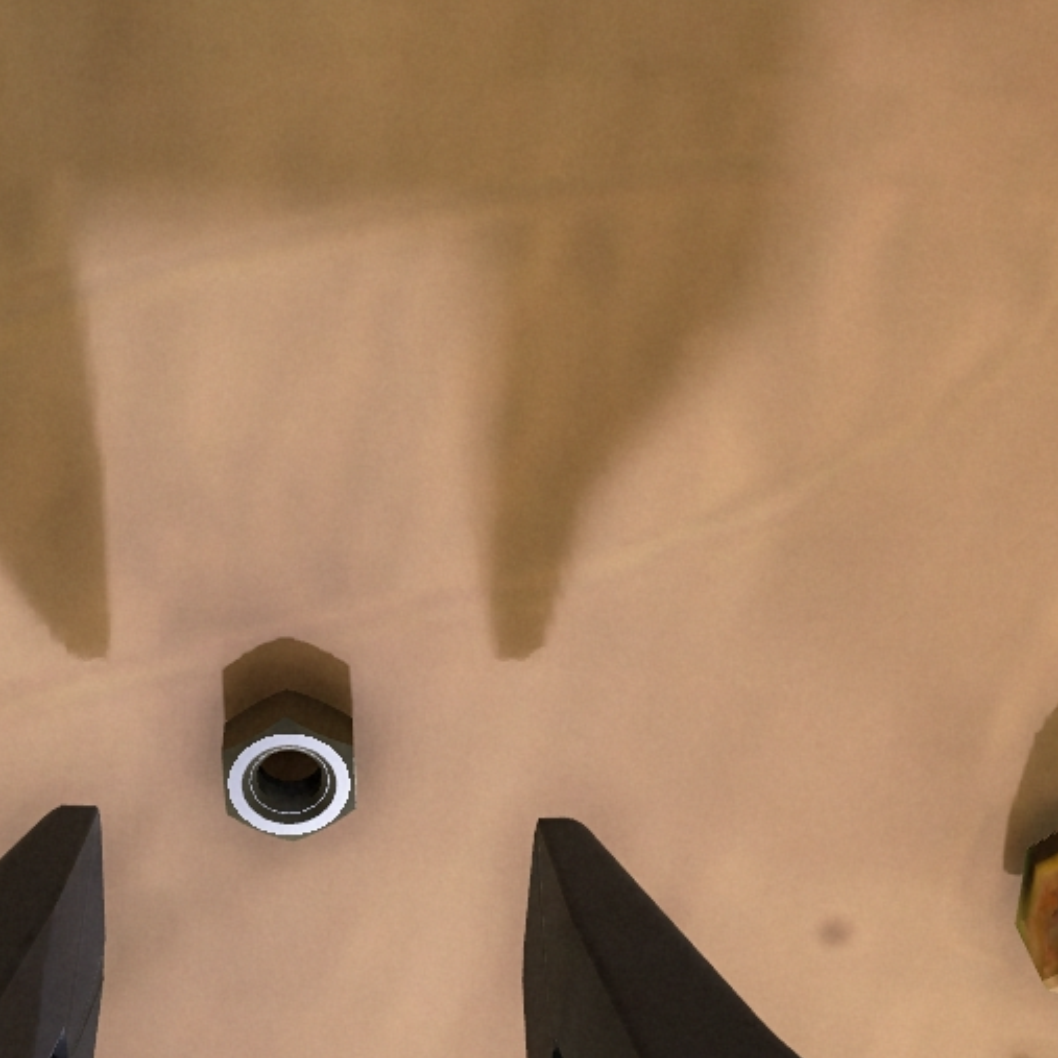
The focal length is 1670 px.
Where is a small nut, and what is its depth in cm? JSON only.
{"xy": [284, 812], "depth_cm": 12.7}
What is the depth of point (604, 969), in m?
0.088
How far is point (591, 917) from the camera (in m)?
0.095
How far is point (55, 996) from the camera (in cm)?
9.6
